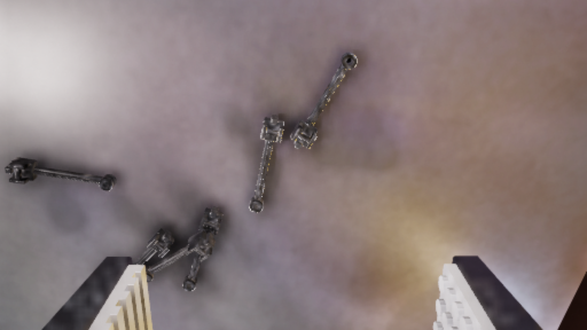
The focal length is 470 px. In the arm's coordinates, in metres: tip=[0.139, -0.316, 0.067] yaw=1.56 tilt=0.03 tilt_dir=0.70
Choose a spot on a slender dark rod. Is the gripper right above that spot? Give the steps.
Slender dark rod: at (275, 126)
Where the gripper would land: (286, 117)
Offset right in the image ≈ -0.005 m
Offset up in the image ≈ -0.003 m
Image right, in the arm's axes = (cos(yaw), sin(yaw)) = (cos(1.56), sin(1.56)) = (0.011, 1.000)
Image up, in the arm's axes = (-sin(yaw), cos(yaw)) = (-1.000, 0.011)
Move = offset right * image right + offset up * image up = -0.005 * (0.011, 1.000) + (-0.003) * (-1.000, 0.011) = (0.003, -0.005) m
New position = tip + move = (0.139, -0.316) + (0.003, -0.005) = (0.142, -0.321) m
Length of the move = sqrt(0.003^2 + (-0.005)^2) = 0.006 m
Lined up (within 0.02 m)? 0.006 < 0.02, so yes
